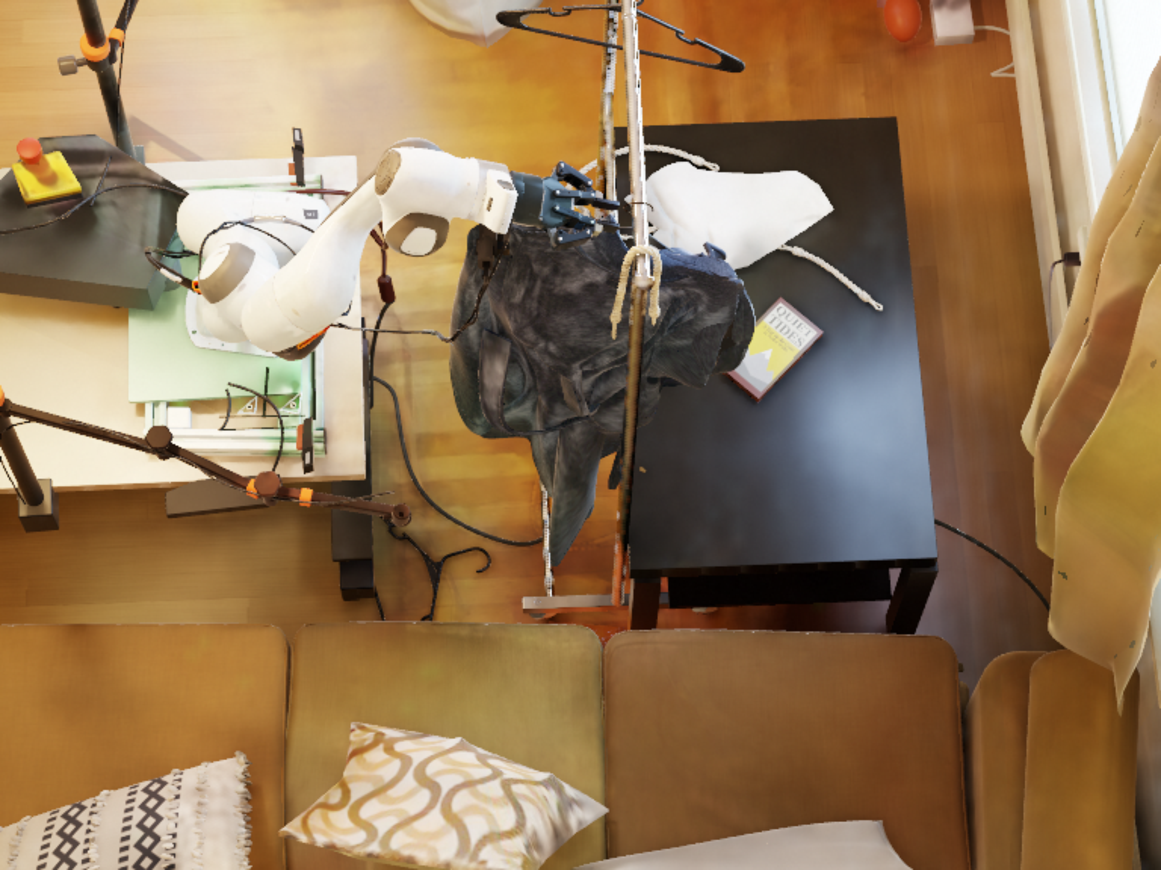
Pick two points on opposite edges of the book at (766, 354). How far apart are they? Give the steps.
Actual size ≈ 18.8 cm
Edge pixels: (738, 386), (802, 314)
Size in the image = √((802 − 738)² + (386 − 314)²) = 96 px
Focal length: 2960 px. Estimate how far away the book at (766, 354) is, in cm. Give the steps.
Depth = focal length × actual size ÷ size in the image = 2960 × 18.8 ÷ 96 = 579.7 cm
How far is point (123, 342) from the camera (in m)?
5.192
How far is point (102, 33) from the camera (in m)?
4.877
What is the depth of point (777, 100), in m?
6.203
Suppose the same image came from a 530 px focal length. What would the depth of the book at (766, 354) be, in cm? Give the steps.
Depth = focal length × actual size ÷ size in the image = 530 × 18.8 ÷ 96 = 103.8 cm
